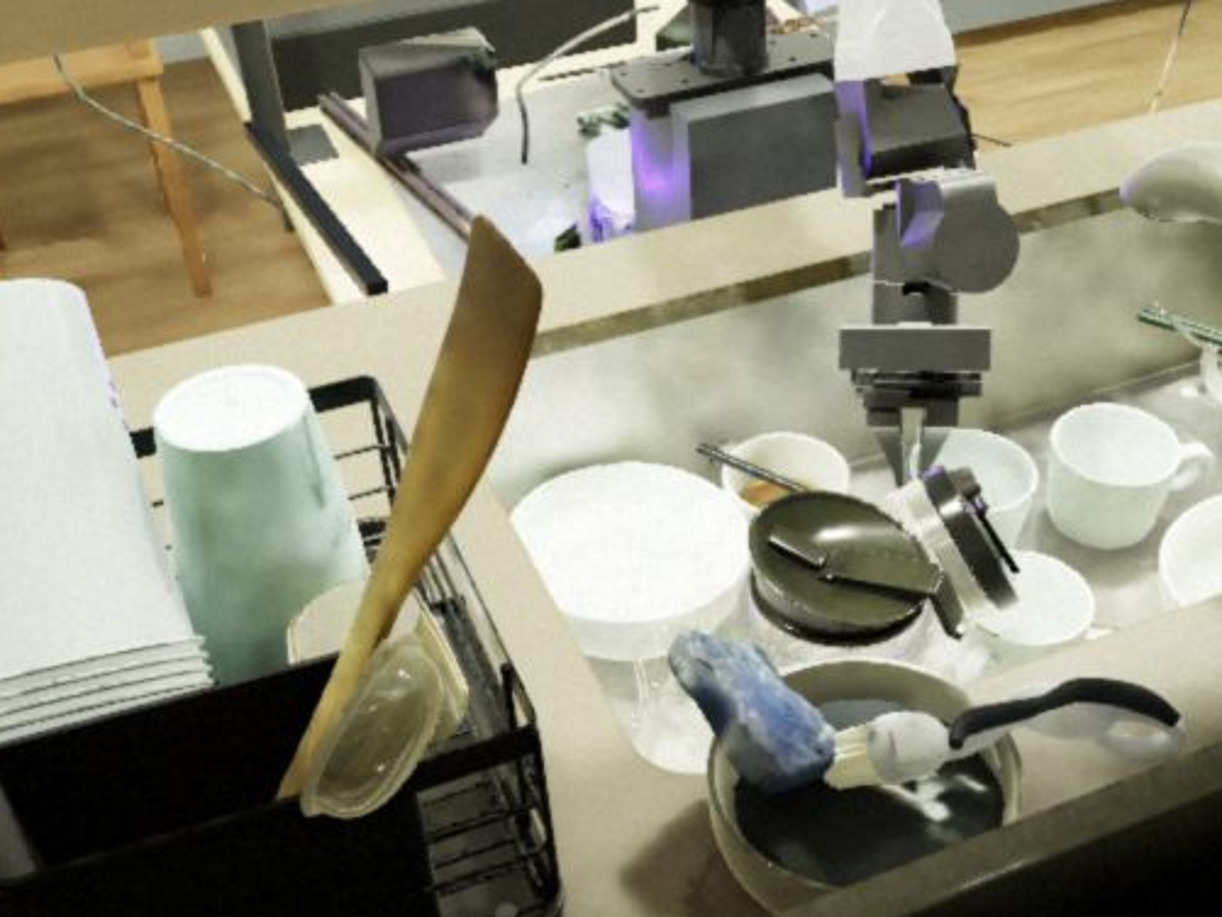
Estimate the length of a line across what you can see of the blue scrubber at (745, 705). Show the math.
Real size: about 8.0 cm
Opposite edges: (680, 634), (814, 780)
Size in the image = sqrt((814 - 680)^2 + (780 - 634)^2) = 198 px
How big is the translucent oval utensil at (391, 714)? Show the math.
Real size: about 6.1 cm
Opposite edges: (333, 816), (426, 654)
Size in the image = sqrt((426 - 333)^2 + (816 - 654)^2) = 187 px
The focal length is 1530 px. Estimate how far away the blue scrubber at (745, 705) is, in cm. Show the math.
Depth = focal length * real size / size in the image = 1530 * 8.0 / 198 = 61.8 cm
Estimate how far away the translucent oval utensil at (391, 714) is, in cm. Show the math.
Depth = focal length * real size / size in the image = 1530 * 6.1 / 187 = 49.9 cm
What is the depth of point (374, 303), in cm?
102.8
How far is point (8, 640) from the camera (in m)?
0.61
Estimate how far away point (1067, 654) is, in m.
0.75
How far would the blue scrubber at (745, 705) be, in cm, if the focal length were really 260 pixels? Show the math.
Depth = focal length * real size / size in the image = 260 * 8.0 / 198 = 10.5 cm
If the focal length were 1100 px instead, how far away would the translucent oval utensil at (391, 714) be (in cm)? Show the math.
Depth = focal length * real size / size in the image = 1100 * 6.1 / 187 = 35.9 cm
